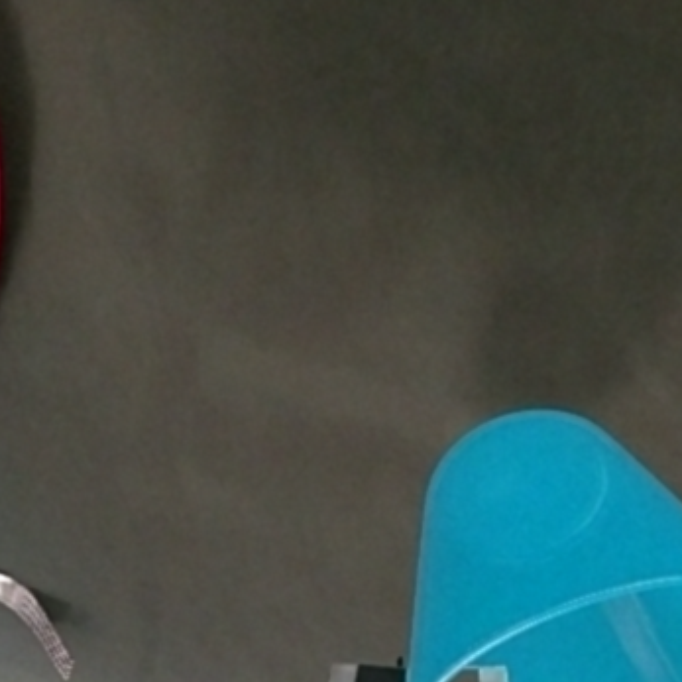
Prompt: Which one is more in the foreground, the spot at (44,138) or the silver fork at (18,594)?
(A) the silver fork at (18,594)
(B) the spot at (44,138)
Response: (B)

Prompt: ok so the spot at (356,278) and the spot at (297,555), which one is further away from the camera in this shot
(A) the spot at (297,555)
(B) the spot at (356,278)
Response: (A)

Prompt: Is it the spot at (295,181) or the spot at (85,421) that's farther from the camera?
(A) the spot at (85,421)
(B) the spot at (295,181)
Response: (A)

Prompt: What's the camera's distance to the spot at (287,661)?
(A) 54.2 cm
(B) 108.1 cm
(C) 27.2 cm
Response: (C)

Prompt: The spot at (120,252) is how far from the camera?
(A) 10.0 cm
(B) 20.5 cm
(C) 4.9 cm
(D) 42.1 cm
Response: (B)

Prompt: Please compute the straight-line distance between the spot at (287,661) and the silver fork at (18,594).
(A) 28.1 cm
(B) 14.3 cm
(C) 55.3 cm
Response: (B)

